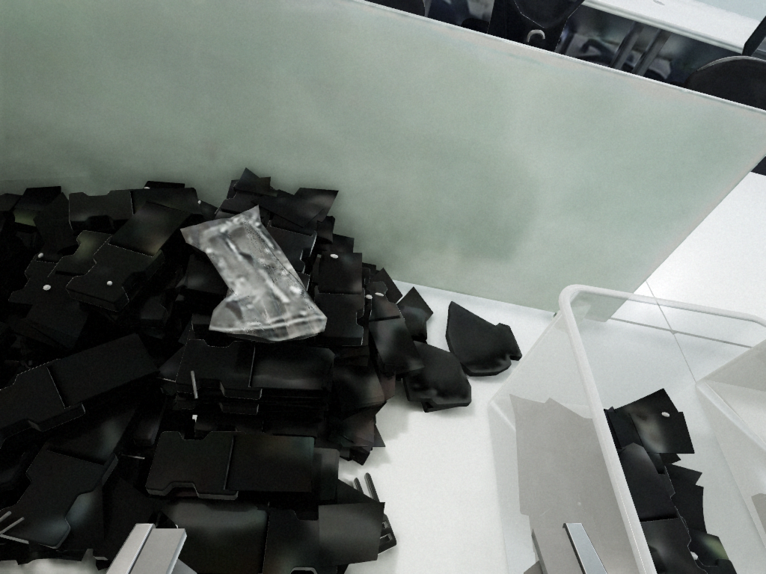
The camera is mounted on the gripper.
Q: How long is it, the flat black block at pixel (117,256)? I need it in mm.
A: 108 mm
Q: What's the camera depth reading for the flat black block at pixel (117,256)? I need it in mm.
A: 364 mm
